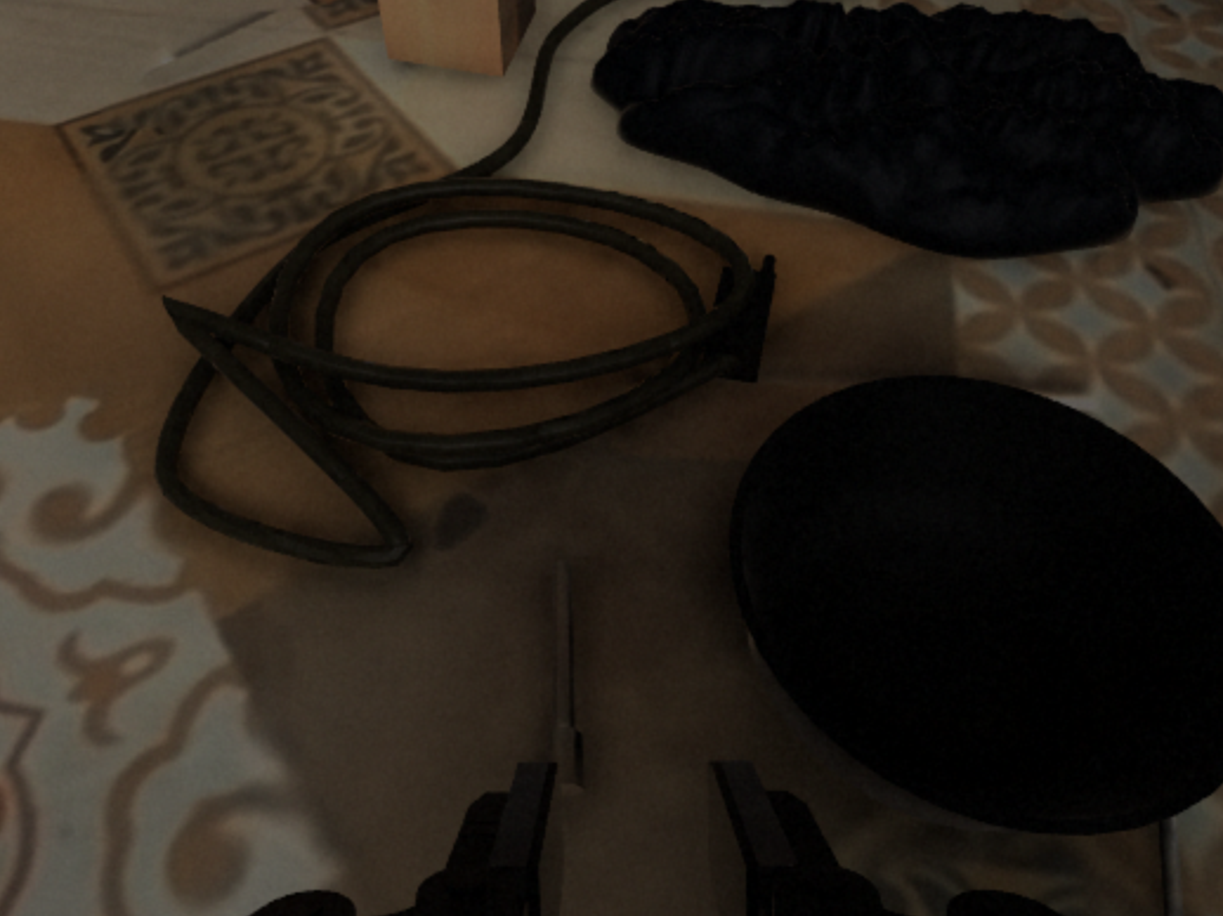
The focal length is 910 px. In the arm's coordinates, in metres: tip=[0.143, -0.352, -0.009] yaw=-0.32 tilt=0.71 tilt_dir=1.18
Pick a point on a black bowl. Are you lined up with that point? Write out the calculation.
Black bowl: at (969, 688)
Spot straight below the gripper: (620, 897)
Offset right in the image: about 0.080 m
Offset up in the image: about 0.044 m
Image right, in the arm's axes = (cos(yaw), sin(yaw)) = (cos(-0.32), sin(-0.32)) = (0.949, -0.315)
Image up, in the arm's axes = (-sin(yaw), cos(yaw)) = (0.315, 0.949)
Move = offset right * image right + offset up * image up = 0.080 * (0.949, -0.315) + 0.044 * (0.315, 0.949) = (0.090, 0.017) m
Goal = tip + move = (0.143, -0.352) + (0.090, 0.017) = (0.233, -0.335) m
Distance to move = sqrt(0.090^2 + 0.017^2) = 0.092 m
Lined up (within 0.02 m)? 0.092 >= 0.02, so no
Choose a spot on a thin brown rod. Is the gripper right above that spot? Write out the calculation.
Thin brown rod: at (560, 744)
Spot straight below the gripper: (620, 897)
Offset right in the image: about -0.013 m
Offset up in the image: about 0.028 m
Image right, in the arm's axes = (cos(yaw), sin(yaw)) = (cos(-0.32), sin(-0.32)) = (0.949, -0.315)
Image up, in the arm's axes = (-sin(yaw), cos(yaw)) = (0.315, 0.949)
Move = offset right * image right + offset up * image up = -0.013 * (0.949, -0.315) + 0.028 * (0.315, 0.949) = (-0.004, 0.031) m
Goal = tip + move = (0.143, -0.352) + (-0.004, 0.031) = (0.139, -0.321) m
Distance to move = sqrt((-0.004)^2 + 0.031^2) = 0.031 m
Lined up (within 0.02 m)? 0.031 >= 0.02, so no
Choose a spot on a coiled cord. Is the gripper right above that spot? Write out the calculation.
Coiled cord: at (747, 293)
Spot straight below the gripper: (620, 897)
Offset right in the image: about 0.040 m
Offset up in the image: about 0.160 m
Image right, in the arm's axes = (cos(yaw), sin(yaw)) = (cos(-0.32), sin(-0.32)) = (0.949, -0.315)
Image up, in the arm's axes = (-sin(yaw), cos(yaw)) = (0.315, 0.949)
Move = offset right * image right + offset up * image up = 0.040 * (0.949, -0.315) + 0.160 * (0.315, 0.949) = (0.088, 0.139) m
Goal = tip + move = (0.143, -0.352) + (0.088, 0.139) = (0.231, -0.213) m
Distance to move = sqrt(0.088^2 + 0.139^2) = 0.165 m
Lined up (within 0.02 m)? 0.165 >= 0.02, so no
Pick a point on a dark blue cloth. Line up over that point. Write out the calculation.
Dark blue cloth: at (1035, 161)
Spot straight below the gripper: (620, 897)
Offset right in the image: about 0.138 m
Offset up in the image: about 0.219 m
Image right, in the arm's axes = (cos(yaw), sin(yaw)) = (cos(-0.32), sin(-0.32)) = (0.949, -0.315)
Image up, in the arm's axes = (-sin(yaw), cos(yaw)) = (0.315, 0.949)
Move = offset right * image right + offset up * image up = 0.138 * (0.949, -0.315) + 0.219 * (0.315, 0.949) = (0.200, 0.164) m
Goal = tip + move = (0.143, -0.352) + (0.200, 0.164) = (0.343, -0.188) m
Distance to move = sqrt(0.200^2 + 0.164^2) = 0.259 m
Lined up already (within 0.02 m)? 0.259 >= 0.02, so no
